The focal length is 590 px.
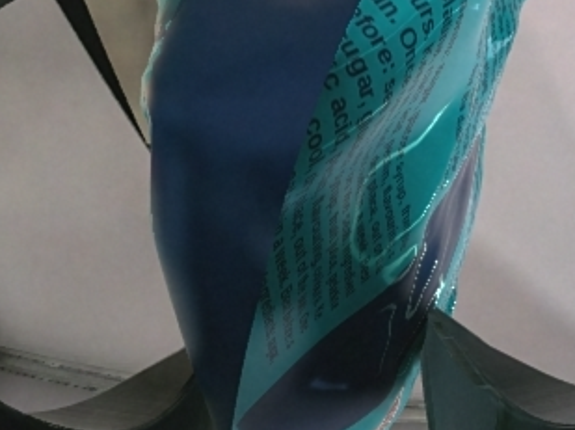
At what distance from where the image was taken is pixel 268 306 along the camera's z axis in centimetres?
7.6

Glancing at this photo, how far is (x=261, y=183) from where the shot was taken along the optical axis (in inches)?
1.73

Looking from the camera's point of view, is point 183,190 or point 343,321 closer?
point 183,190

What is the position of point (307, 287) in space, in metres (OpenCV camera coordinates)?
(0.003, 0.010, 0.084)

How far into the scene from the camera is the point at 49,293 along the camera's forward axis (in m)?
0.703

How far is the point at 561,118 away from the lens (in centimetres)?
47.3

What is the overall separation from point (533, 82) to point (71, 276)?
0.551 meters

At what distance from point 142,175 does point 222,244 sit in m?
0.546

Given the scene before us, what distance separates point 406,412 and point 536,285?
0.229 metres

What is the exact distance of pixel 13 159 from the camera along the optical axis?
58.9 cm

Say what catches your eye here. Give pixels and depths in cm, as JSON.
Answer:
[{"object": "blue candy bag", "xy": [382, 21], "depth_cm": 5.5}]

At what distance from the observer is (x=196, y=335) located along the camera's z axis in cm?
5.3

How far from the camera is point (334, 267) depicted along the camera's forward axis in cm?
8.7

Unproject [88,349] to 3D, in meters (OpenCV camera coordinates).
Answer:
(-0.270, 0.186, 0.755)

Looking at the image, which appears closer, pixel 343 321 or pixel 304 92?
pixel 304 92

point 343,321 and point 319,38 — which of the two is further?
point 343,321

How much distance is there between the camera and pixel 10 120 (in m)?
0.560
